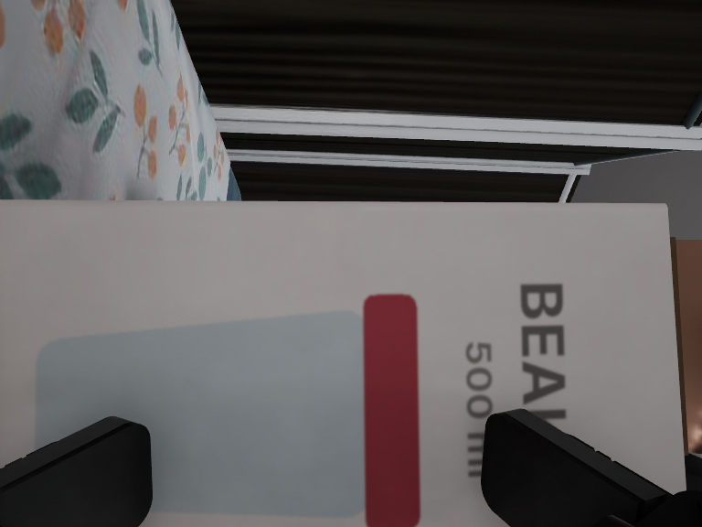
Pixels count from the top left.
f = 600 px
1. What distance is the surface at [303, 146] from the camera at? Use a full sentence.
The surface at [303, 146] lies at roughly 51.7 inches from the camera.
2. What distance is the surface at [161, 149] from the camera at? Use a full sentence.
The surface at [161, 149] lies at roughly 19.7 inches from the camera.
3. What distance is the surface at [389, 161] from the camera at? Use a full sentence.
The surface at [389, 161] lies at roughly 57.4 inches from the camera.
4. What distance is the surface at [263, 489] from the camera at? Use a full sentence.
The surface at [263, 489] lies at roughly 5.0 inches from the camera.
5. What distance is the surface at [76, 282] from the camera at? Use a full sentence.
The surface at [76, 282] lies at roughly 5.0 inches from the camera.
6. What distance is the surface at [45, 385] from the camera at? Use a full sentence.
The surface at [45, 385] lies at roughly 4.9 inches from the camera.
